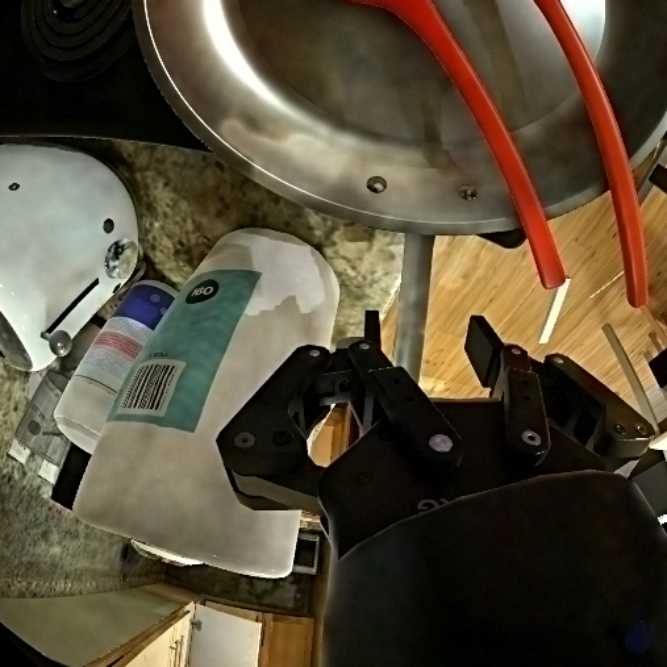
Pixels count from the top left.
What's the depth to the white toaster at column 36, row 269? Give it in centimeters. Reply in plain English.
Relative to the camera, the white toaster at column 36, row 269 sits at a depth of 17.1 cm.
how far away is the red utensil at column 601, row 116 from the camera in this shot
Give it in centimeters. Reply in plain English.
The estimated depth of the red utensil at column 601, row 116 from the camera is 9.5 cm.
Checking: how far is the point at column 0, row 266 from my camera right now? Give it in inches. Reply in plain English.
The point at column 0, row 266 is at a depth of 5.6 in.
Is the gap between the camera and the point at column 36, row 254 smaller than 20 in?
Yes
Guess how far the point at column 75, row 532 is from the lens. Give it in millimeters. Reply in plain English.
The distance between the lens and the point at column 75, row 532 is 588 mm.
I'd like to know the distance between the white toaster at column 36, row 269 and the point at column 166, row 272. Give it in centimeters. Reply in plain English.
From the white toaster at column 36, row 269 to the point at column 166, row 272 it is 19.3 cm.
